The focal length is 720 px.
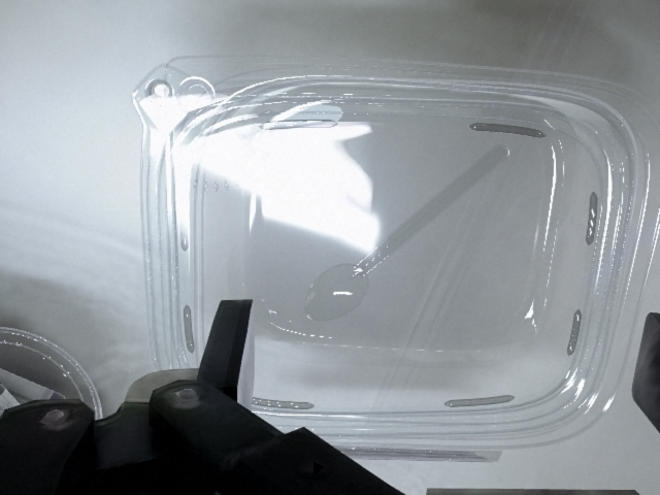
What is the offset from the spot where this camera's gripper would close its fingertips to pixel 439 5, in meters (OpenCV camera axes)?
(0.021, -0.118, 0.128)

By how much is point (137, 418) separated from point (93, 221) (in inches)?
9.06

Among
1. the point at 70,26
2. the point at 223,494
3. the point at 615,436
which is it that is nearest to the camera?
the point at 223,494

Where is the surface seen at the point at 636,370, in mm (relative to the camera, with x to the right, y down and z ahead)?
(68, 27, 161)

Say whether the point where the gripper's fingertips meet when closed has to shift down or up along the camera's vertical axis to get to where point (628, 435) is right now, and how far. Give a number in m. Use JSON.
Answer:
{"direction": "down", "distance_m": 0.081}

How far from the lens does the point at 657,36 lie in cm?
30.6

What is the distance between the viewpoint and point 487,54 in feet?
1.007

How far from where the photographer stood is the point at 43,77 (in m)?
0.305

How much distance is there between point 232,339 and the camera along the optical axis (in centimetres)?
13.5

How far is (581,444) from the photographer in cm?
37.9

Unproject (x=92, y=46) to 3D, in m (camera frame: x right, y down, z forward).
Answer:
(-0.099, -0.084, 0.302)

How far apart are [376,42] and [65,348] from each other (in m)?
0.206

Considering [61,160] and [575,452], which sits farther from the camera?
[575,452]

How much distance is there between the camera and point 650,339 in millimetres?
153

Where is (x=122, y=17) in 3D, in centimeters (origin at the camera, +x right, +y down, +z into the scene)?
(-8.6, -9.5, 29.8)

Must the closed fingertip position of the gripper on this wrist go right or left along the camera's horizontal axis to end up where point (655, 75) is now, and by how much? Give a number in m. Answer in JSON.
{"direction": "right", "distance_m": 0.116}

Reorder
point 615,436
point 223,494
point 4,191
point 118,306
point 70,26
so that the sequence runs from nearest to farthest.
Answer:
point 223,494 → point 70,26 → point 4,191 → point 118,306 → point 615,436

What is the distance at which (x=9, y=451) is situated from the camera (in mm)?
97

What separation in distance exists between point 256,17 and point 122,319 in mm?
154

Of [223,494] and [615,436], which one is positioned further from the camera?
[615,436]

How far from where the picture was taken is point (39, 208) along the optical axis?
0.326 meters

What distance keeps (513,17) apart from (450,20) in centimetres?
2.6

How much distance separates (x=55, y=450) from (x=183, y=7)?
23.7 centimetres

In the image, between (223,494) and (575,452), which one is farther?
(575,452)

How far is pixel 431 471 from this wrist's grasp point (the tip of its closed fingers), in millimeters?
235

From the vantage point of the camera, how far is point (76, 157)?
0.318m
